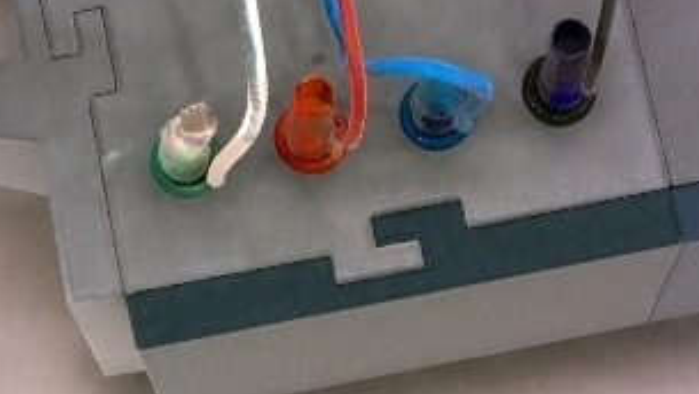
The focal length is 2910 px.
what depth is the white cable at x=250, y=127 at
0.462 m
How far back from the lens is the spot at x=640, y=42?
0.531 m
How far back from the lens is the spot at x=622, y=349?
0.607 m
How big is the depth gap between the spot at x=649, y=363 and the spot at x=399, y=214?
0.083 m
What's the range from the camera to the spot at x=273, y=257?
0.522 m
Measure the spot at x=622, y=349 to the white cable at x=250, y=127, straight line.
0.167 m
The spot at x=399, y=214 from the spot at x=496, y=33, distance?
0.038 m
Is the spot at x=207, y=333 nearer than 0.3 m to the camera or not? Return a boolean.
False
